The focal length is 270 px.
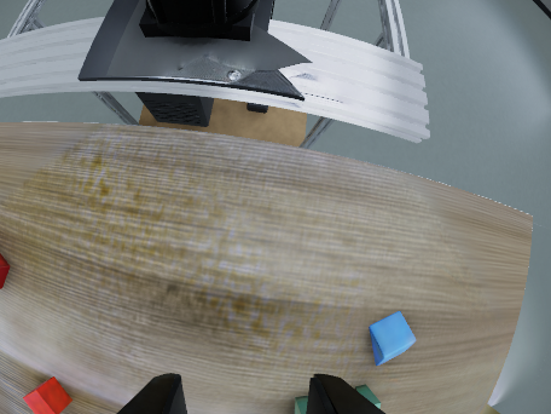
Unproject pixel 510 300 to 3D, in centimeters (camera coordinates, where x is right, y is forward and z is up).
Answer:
(27.6, 21.3, -10.2)

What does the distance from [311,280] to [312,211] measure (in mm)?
48

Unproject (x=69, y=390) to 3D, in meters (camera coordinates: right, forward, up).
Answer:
(-0.177, 0.147, -0.166)

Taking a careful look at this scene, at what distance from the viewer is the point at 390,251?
7.60 inches

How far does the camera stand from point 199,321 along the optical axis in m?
0.170

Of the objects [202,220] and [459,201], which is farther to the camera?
[459,201]

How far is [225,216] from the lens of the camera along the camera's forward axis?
7.01 inches

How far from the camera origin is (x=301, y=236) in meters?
0.184

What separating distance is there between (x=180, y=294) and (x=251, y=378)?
0.084 m

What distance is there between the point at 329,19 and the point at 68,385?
81.2cm

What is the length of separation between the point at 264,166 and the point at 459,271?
0.199m

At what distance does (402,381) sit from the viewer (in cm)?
18.8

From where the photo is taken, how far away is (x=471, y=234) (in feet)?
0.679

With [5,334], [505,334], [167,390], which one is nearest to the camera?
[167,390]

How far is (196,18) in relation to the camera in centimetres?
14.4

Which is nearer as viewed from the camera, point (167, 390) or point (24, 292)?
point (167, 390)

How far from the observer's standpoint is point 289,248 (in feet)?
0.598
